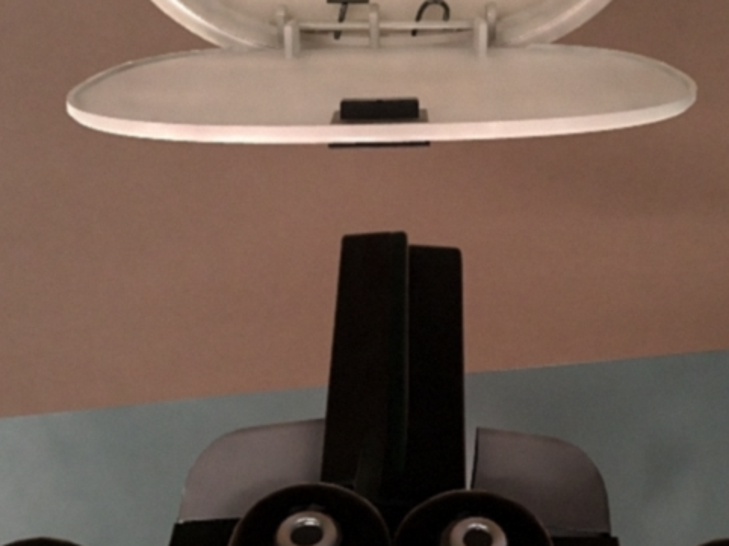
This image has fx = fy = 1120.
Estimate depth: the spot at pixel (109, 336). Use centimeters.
56 cm
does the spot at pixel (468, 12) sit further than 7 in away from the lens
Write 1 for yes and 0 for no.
1
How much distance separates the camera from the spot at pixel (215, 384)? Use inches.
23 in
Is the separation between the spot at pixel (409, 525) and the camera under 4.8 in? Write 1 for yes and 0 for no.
1
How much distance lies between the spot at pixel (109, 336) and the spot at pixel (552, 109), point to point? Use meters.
0.41 m
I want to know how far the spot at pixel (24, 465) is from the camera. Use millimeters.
1963 mm
